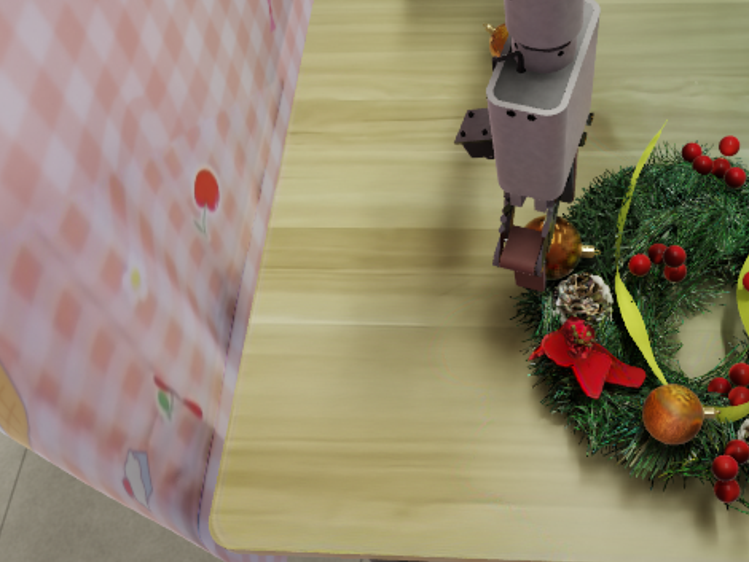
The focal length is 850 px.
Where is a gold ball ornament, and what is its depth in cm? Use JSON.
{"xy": [670, 405], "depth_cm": 52.8}
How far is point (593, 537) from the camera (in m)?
0.596
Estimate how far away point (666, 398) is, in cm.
53.1
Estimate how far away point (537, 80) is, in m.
0.444
